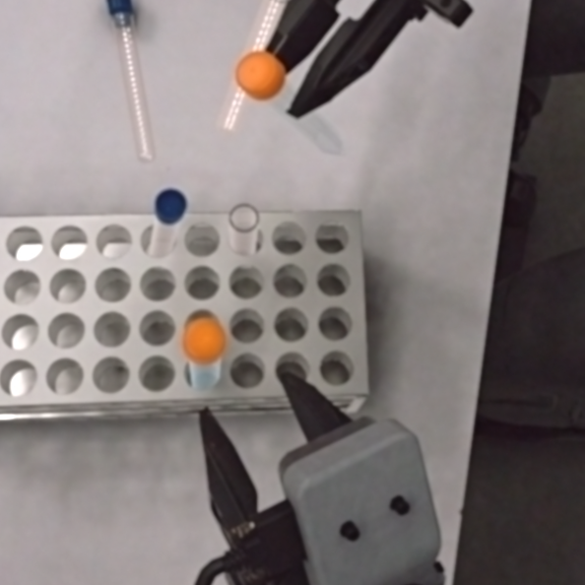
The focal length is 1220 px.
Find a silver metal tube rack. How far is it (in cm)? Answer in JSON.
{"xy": [53, 299], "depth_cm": 63.9}
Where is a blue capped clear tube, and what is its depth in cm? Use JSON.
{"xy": [143, 146], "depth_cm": 73.5}
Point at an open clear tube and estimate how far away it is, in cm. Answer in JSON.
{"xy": [240, 244], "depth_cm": 64.4}
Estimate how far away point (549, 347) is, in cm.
78.8
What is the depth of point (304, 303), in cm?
65.1
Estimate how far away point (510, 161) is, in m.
1.214
